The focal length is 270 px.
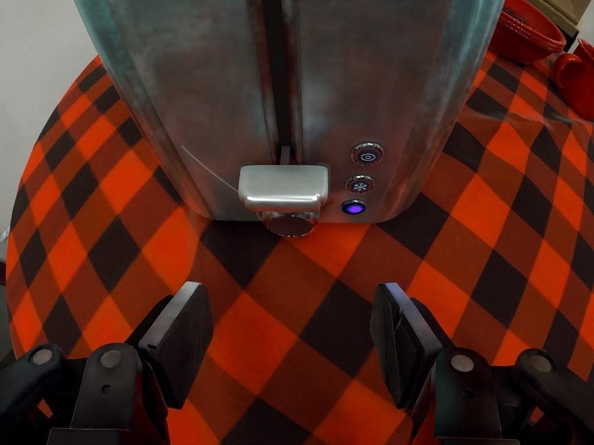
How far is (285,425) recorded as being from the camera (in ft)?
0.402

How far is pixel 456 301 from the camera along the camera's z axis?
14.3 centimetres

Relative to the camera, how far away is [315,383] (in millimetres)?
133

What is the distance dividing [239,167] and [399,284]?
0.110 m

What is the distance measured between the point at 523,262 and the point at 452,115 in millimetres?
144

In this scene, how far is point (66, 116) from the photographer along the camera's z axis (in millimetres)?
228

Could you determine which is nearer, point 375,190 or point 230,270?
point 375,190

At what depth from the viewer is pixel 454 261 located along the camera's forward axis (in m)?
0.153

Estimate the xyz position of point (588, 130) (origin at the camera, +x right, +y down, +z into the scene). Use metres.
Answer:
(0.356, -0.113, 0.184)

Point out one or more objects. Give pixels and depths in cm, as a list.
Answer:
- red bowl (521,13): 22.0 cm

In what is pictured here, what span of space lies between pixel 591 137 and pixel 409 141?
34.9 centimetres

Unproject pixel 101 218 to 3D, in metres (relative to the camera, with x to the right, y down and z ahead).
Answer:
(-0.152, -0.003, 0.175)

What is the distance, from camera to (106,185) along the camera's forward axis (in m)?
0.185

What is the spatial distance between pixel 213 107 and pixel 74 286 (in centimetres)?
18.5

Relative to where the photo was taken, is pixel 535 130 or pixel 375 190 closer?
pixel 375 190

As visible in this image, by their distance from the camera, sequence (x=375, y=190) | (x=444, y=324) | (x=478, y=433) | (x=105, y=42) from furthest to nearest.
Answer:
(x=444, y=324) → (x=375, y=190) → (x=105, y=42) → (x=478, y=433)

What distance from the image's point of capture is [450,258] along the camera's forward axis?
154 mm

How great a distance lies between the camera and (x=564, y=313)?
0.131 m
